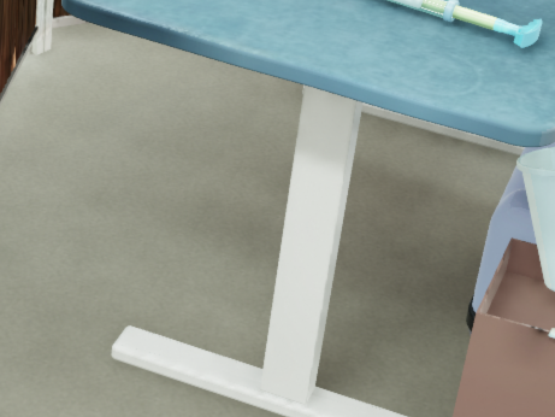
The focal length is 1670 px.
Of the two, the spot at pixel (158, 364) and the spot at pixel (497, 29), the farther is the spot at pixel (158, 364).
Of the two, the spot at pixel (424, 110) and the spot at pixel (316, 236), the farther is the spot at pixel (316, 236).
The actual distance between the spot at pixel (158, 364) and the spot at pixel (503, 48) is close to 0.83 meters.
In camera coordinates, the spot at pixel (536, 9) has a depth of 2.41 meters.
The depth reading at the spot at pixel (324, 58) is 2.22 meters.
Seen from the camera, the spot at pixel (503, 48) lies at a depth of 2.30 meters.
